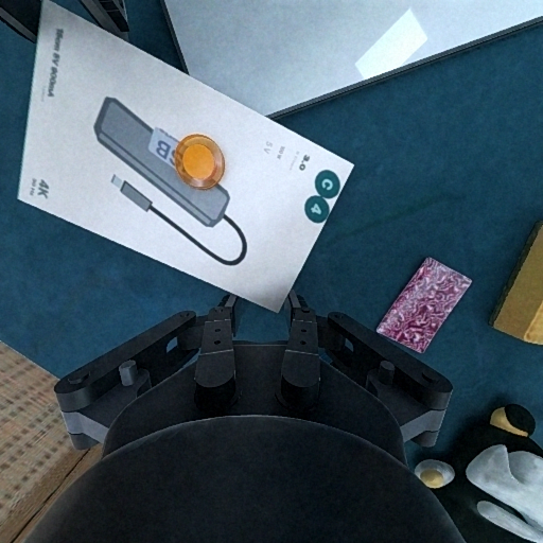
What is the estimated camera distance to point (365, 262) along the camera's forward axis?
7.17 inches

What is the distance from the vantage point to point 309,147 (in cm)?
11.4

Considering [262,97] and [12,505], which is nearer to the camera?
[262,97]

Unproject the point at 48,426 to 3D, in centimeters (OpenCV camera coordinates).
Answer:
(-45.8, 31.9, 38.6)

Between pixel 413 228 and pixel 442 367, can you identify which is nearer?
pixel 413 228

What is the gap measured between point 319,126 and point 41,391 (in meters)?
0.714

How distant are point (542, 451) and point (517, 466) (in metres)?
0.051

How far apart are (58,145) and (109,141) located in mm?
32

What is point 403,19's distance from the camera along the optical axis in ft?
0.449

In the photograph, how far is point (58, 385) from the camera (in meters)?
0.061

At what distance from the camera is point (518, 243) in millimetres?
177

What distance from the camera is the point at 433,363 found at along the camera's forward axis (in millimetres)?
206

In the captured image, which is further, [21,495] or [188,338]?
[21,495]

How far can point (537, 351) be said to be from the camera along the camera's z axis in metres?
0.202

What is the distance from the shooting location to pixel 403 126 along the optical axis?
0.157 m

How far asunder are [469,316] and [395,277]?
9.2 cm

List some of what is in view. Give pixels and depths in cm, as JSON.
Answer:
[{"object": "pink patterned card", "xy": [422, 325], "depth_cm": 19.4}]

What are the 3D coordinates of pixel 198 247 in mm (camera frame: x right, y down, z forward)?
(-50, -16, 130)
